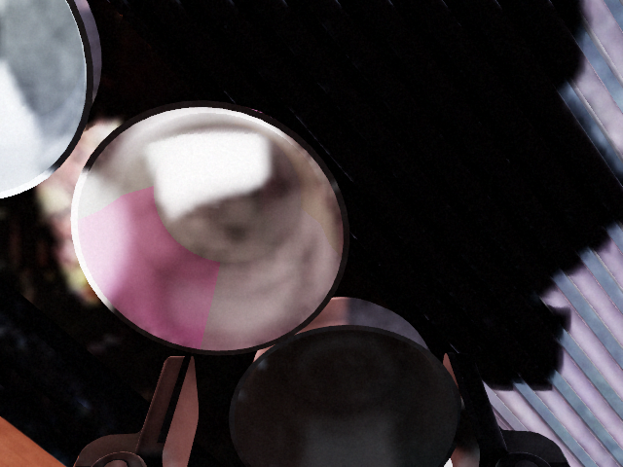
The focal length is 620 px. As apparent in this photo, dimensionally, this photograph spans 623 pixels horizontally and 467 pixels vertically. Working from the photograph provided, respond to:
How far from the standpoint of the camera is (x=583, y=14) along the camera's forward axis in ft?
0.47

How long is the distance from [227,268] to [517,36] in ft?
0.29

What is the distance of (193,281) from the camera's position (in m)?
0.15

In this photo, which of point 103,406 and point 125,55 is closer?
point 125,55

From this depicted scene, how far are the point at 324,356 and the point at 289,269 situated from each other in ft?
0.12

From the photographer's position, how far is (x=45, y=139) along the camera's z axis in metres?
0.14

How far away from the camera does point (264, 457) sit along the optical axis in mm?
157

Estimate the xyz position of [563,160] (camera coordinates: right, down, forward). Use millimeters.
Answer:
(66, -19, 161)

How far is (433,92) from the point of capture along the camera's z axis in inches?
5.94

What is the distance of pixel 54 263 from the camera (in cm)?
16.9

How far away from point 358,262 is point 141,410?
8.5 centimetres

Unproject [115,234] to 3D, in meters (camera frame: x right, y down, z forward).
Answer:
(-0.044, 0.000, 0.140)

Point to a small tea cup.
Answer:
(183, 179)

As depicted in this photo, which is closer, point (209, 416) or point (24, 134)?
point (24, 134)

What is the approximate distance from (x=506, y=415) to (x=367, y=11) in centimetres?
13.0

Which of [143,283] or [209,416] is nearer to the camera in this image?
[143,283]

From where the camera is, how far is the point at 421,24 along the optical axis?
0.485 ft

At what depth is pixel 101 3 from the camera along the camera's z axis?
14.2 centimetres
